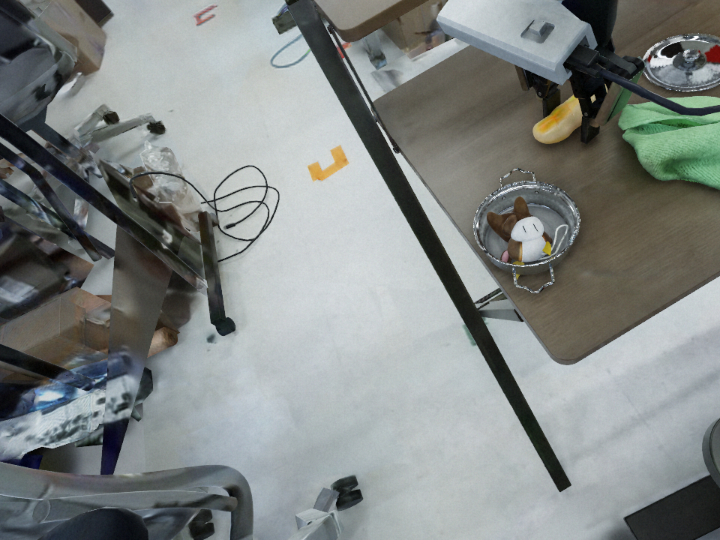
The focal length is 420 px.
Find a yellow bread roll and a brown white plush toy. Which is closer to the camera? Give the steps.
Yellow bread roll: pixel (571, 112), depth ≈ 47.0 cm
Brown white plush toy: pixel (525, 233), depth ≈ 39.1 cm
Compare the depths: 39.1 < 47.0
Answer: brown white plush toy
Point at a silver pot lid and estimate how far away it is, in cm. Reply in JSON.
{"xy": [676, 60], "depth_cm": 49.0}
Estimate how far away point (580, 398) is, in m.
1.000
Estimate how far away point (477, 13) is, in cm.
33.5
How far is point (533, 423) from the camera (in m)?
0.833
